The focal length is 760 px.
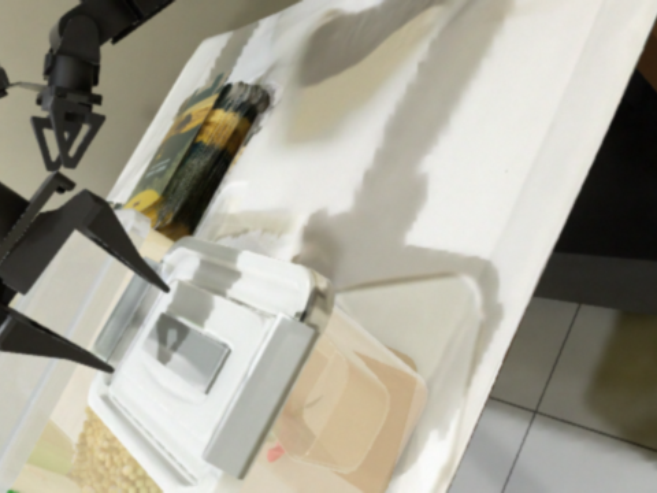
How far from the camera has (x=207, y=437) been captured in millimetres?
436

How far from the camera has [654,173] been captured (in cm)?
111.7

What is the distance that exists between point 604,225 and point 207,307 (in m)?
0.798

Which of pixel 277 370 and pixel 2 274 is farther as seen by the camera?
pixel 2 274

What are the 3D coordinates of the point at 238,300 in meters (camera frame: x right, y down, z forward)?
(-0.060, 0.036, 0.507)

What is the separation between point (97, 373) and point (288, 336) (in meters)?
0.260

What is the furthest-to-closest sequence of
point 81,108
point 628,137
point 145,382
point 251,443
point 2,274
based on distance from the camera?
point 628,137 → point 81,108 → point 145,382 → point 2,274 → point 251,443

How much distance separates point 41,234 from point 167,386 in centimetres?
13.2

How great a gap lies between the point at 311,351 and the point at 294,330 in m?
0.021

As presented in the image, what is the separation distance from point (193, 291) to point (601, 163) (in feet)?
2.828

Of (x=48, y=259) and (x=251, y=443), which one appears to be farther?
(x=48, y=259)

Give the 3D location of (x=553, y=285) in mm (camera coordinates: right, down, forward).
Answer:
(399, 69, 1344)

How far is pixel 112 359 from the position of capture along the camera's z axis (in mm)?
605

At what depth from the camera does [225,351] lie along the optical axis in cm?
46.3

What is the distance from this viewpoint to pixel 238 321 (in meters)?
0.477

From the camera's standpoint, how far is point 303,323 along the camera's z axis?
1.340 feet

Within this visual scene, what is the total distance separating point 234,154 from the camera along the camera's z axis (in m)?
0.983

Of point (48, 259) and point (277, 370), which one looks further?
point (48, 259)

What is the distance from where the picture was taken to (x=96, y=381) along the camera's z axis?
1.962ft

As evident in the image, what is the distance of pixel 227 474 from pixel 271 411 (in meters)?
0.042

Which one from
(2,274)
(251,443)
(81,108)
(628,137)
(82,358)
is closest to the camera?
(251,443)

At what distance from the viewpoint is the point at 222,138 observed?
961 mm

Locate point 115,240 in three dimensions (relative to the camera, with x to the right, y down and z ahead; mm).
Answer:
(-129, -4, 464)
